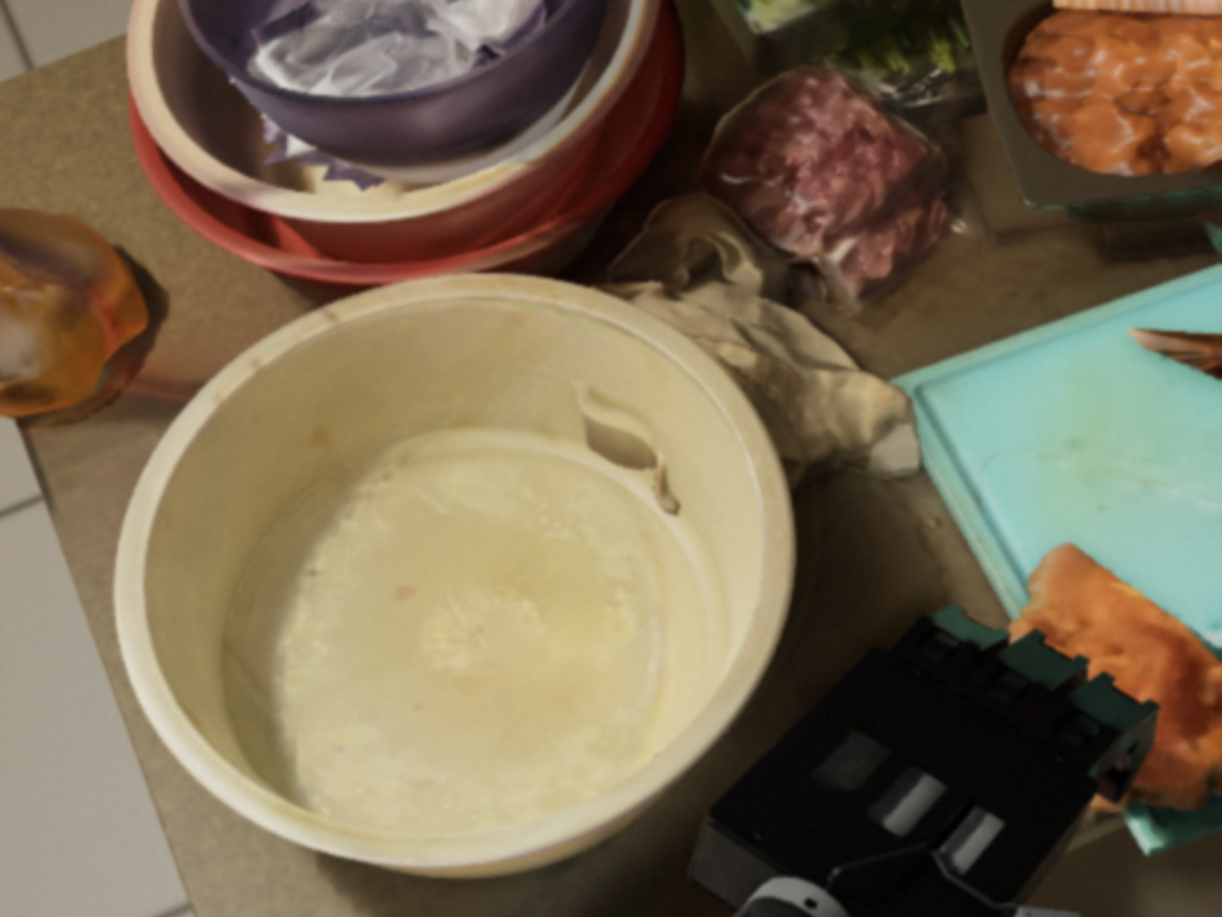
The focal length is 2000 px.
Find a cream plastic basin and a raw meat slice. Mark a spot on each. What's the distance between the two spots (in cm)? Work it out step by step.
Cream plastic basin: pixel (366, 461), depth ≈ 115.6 cm
Raw meat slice: pixel (1206, 362), depth ≈ 111.0 cm
Gap across the image ≈ 47.2 cm
Depth gap = 115.6 - 111.0 = 4.6 cm
Total distance = √(gap across the image² + depth gap²) = √(47.2² + 4.6²) = 47.4 cm
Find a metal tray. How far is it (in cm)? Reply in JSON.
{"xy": [1061, 186], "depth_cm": 113.1}
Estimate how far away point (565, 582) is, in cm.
110.3
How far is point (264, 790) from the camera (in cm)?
94.0
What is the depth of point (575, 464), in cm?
114.4
